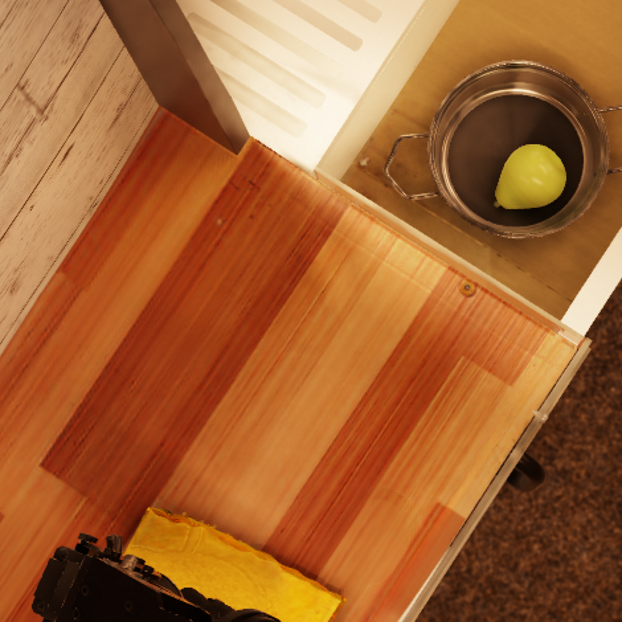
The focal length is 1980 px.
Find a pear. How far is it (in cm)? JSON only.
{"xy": [540, 170], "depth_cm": 107.5}
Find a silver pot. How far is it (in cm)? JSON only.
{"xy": [461, 155], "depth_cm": 111.4}
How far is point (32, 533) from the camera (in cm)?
100.2
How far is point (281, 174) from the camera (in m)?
1.018
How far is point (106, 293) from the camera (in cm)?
101.7
